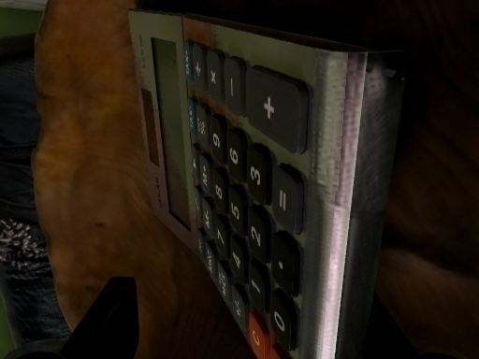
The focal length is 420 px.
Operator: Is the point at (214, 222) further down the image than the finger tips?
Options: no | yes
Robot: no
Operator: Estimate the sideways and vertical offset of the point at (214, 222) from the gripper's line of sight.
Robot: 0.3 inches to the left, then 0.6 inches up.
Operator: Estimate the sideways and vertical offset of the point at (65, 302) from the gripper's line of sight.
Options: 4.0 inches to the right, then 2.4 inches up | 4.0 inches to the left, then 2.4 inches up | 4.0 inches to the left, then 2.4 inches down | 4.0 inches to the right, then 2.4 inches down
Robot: 4.0 inches to the left, then 2.4 inches down
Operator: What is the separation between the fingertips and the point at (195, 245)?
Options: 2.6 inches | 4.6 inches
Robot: 2.6 inches
